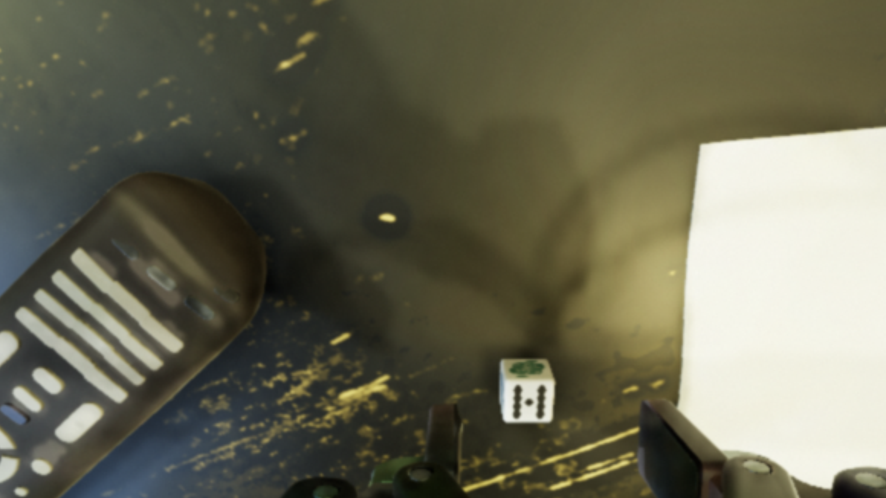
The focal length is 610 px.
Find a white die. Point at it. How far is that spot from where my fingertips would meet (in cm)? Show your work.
Where the fingertips would meet: at (546, 429), depth ~ 16.9 cm
White die: at (521, 385), depth ~ 19.3 cm
Ahead = object depth - fingertip depth = 19.3 - 16.9 = 2.4 cm
Right of the fingertips ~ -0.3 cm
Down from the fingertips ~ -1.0 cm
Straight-line distance = sqrt(ahead**2 + right**2 + down**2) = sqrt(2.4**2 + (-0.3)**2 + (-1.0)**2) = 2.6 cm
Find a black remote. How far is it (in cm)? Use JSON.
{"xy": [98, 330], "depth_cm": 17.1}
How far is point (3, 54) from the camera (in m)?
0.172
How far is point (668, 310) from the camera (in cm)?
20.0
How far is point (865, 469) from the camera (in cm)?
11.7
